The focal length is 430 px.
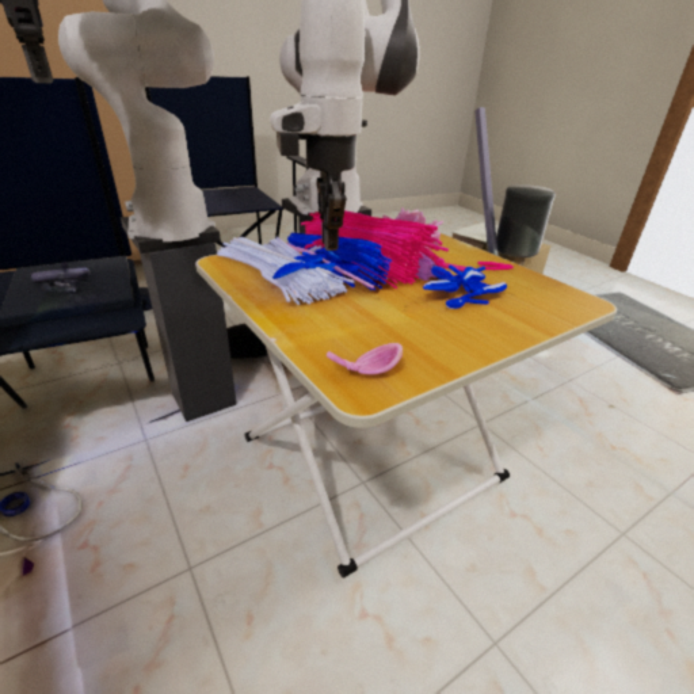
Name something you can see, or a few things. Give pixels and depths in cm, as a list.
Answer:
- dark grey canister (526, 199): 148.7 cm
- light pink petal (389, 358): 57.4 cm

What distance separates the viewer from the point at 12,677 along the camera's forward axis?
66.3 centimetres

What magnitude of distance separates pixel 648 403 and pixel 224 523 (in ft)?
4.040

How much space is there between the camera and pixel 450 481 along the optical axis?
1012 millimetres

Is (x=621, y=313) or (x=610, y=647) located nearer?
(x=610, y=647)

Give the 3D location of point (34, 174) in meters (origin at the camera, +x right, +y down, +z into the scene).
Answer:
(-0.789, -0.436, 1.094)

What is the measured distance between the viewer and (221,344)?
109.6cm

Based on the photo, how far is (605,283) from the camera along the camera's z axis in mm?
2043

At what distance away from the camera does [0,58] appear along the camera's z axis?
1464 millimetres

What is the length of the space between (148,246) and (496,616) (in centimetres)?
97.1

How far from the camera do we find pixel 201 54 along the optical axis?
0.787 m

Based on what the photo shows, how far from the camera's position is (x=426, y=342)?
0.637 metres

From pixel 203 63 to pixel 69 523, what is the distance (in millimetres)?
938

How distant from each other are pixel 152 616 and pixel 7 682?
0.206m

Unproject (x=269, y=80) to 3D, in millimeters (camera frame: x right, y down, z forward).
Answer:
(-408, -1394, 2267)

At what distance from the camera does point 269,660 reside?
693mm

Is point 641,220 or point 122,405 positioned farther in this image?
point 641,220

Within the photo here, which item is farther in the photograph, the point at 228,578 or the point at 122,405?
the point at 122,405
